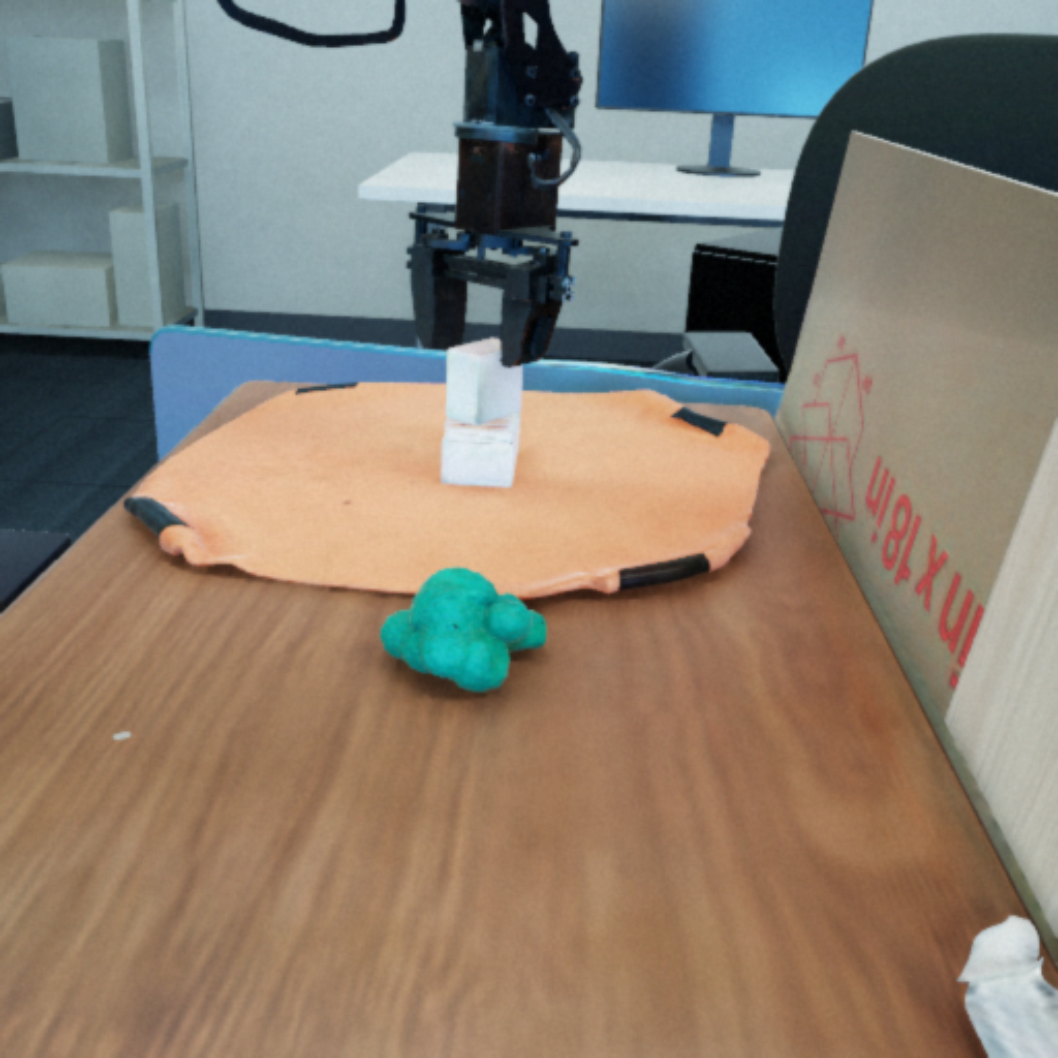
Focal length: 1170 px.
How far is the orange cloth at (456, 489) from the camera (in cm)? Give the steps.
Physical span ≈ 29.6 cm
Endpoints: (144, 479), (754, 500)
Span in the image = √((754 − 144)² + (500 − 479)²) = 610 px
Depth = focal length × physical span / span in the image = 1170 × 29.6 / 610 = 56.8 cm
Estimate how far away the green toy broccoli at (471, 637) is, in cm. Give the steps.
Physical span ≈ 4.0 cm
Endpoints: (413, 599), (509, 663)
Span in the image = √((509 − 413)² + (663 − 599)²) = 115 px
Depth = focal length × physical span / span in the image = 1170 × 4.0 / 115 = 40.7 cm
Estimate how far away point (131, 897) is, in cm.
29.8
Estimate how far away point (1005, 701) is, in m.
0.350
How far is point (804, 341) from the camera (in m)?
0.690
